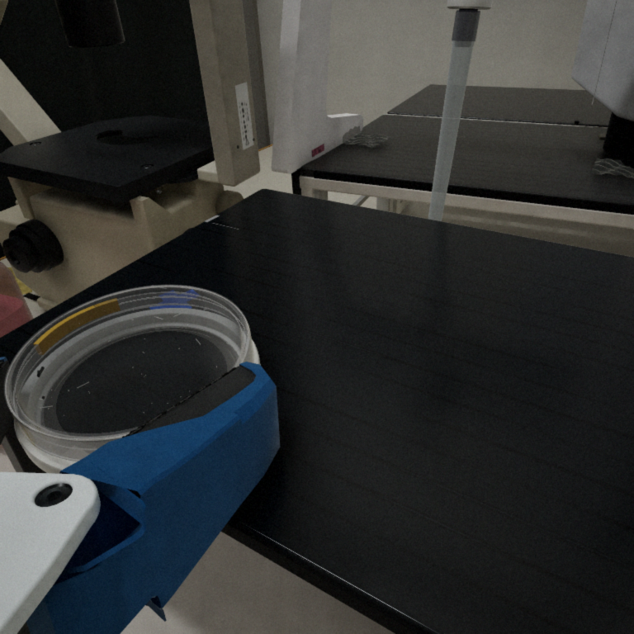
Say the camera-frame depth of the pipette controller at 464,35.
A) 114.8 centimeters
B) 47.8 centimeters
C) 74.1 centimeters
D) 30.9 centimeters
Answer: D)
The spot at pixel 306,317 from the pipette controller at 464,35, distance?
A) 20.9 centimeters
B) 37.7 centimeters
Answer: A)
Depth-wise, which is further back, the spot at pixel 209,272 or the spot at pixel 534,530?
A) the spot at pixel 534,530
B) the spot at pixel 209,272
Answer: B)
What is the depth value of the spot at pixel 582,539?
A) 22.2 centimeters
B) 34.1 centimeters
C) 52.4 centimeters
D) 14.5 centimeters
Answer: D)
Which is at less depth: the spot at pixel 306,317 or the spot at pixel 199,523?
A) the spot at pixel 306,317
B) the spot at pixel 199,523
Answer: B)
